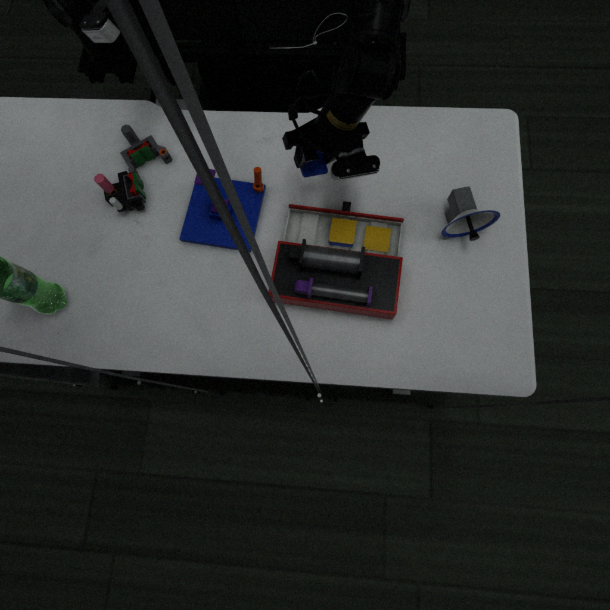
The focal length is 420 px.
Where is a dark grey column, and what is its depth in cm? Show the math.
Position in the image: (329, 259)
Edges: (287, 253), (363, 263)
Size in pixels = √((363 - 287)² + (263 - 253)²) = 77 px
Real size ≈ 13.5 cm
Depth = focal length · real size / size in pixels = 420 · 13.5 / 77 = 73.6 cm
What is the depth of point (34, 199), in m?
0.88
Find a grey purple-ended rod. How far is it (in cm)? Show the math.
Position in the image: (358, 296)
Edges: (294, 286), (371, 297)
Size in pixels = √((371 - 294)² + (297 - 286)²) = 78 px
Real size ≈ 13.6 cm
Depth = focal length · real size / size in pixels = 420 · 13.6 / 78 = 73.2 cm
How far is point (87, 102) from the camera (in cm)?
93.9
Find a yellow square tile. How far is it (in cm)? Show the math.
Position in the image: (381, 242)
Edges: (364, 237), (389, 240)
Size in pixels = √((389 - 364)² + (240 - 237)²) = 25 px
Real size ≈ 4.8 cm
Depth = focal length · real size / size in pixels = 420 · 4.8 / 25 = 80.6 cm
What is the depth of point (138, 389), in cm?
152.2
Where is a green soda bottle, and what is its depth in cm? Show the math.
Position in the image: (14, 276)
Edges: (21, 304), (36, 274)
Size in pixels = √((36 - 21)² + (304 - 274)²) = 34 px
Real size ≈ 5.8 cm
Depth = focal length · real size / size in pixels = 420 · 5.8 / 34 = 71.6 cm
